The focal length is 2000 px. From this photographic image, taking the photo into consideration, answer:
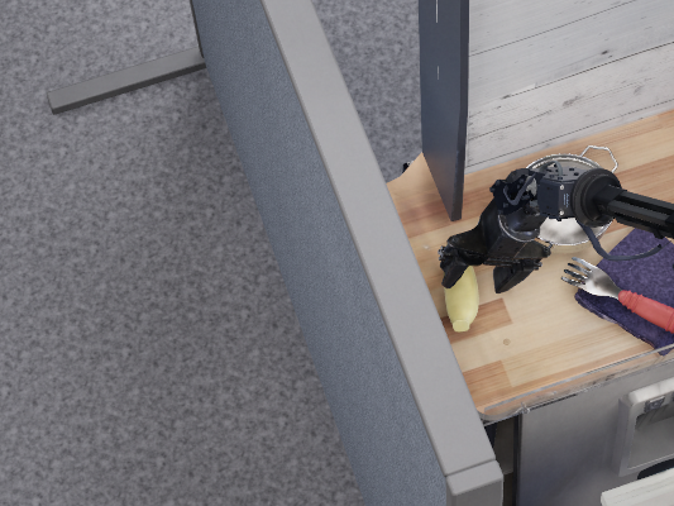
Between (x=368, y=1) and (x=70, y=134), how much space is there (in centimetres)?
45.6

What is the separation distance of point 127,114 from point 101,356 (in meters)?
0.365

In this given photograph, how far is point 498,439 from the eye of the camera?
218.1 cm

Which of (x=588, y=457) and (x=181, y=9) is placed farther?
(x=181, y=9)

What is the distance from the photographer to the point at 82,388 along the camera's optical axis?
2548 millimetres

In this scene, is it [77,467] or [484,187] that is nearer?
[484,187]

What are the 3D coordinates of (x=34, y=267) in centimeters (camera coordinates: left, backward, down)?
(39.7, -263.5, 1.9)

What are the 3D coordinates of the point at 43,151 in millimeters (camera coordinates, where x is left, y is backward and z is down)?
(398, -2719, -138)

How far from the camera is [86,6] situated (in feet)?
9.281

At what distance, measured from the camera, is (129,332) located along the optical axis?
2582 mm

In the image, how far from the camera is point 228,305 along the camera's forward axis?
2.592 metres

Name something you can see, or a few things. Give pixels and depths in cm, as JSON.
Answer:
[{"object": "fork", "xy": [639, 306], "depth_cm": 187.2}]

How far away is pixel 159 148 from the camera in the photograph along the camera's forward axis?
2.711 metres

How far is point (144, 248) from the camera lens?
8.659 ft

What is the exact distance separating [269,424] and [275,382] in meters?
0.057

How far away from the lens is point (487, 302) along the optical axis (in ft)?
6.244

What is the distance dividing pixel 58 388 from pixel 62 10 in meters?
0.586

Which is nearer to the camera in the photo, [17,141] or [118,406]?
[118,406]
